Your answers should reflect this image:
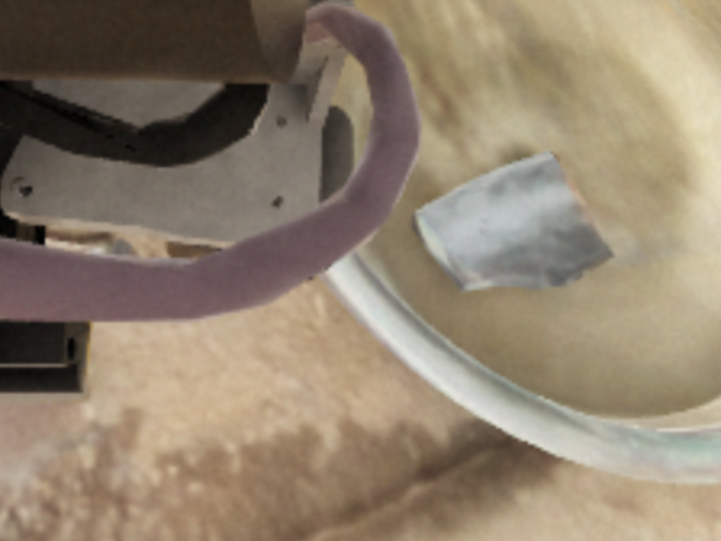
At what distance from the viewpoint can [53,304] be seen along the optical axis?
71 millimetres

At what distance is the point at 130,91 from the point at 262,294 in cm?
12.9

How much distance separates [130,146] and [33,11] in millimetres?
32

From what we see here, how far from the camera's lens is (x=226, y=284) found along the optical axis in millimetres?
84

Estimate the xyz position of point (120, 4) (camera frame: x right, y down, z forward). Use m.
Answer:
(-0.029, -0.032, 0.112)

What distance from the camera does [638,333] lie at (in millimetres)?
474

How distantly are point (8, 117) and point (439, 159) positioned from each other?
35.1cm

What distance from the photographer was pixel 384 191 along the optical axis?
0.114 metres

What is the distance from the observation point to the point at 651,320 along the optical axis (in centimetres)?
47.9

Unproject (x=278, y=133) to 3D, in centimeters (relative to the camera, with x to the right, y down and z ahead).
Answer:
(-1.9, -3.2, 21.3)

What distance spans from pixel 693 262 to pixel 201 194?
0.376 metres

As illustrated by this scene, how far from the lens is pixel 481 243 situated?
1.485ft

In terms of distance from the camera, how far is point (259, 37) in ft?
0.379

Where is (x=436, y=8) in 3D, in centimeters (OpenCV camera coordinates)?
(4.5, -15.2, 52.2)

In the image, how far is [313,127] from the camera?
0.216 metres

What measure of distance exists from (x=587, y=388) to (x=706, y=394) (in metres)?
0.063

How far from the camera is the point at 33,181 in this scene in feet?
0.661
